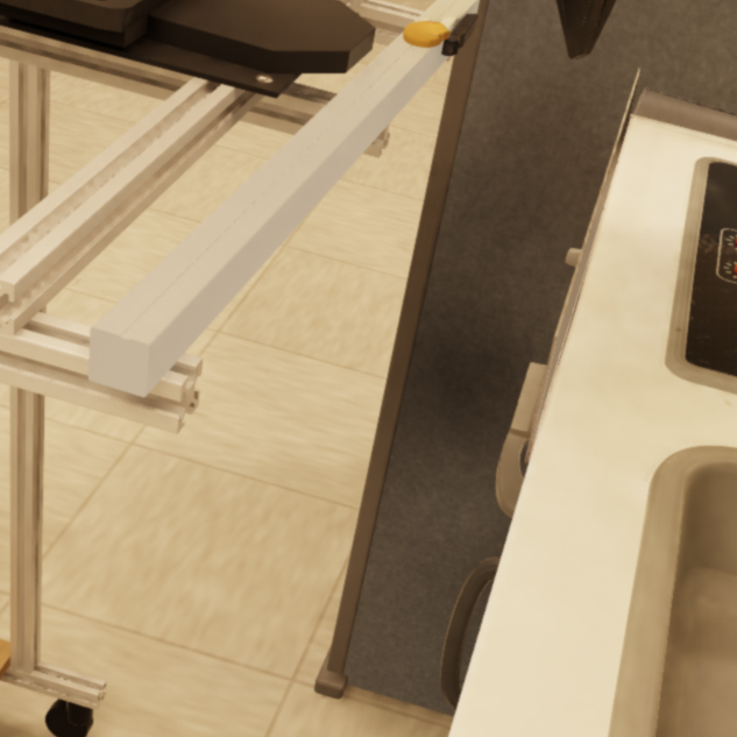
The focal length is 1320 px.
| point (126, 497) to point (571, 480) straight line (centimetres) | 109.7 |
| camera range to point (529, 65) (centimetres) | 102.9 |
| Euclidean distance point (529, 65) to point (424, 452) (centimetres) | 35.4 |
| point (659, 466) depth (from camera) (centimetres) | 52.0 |
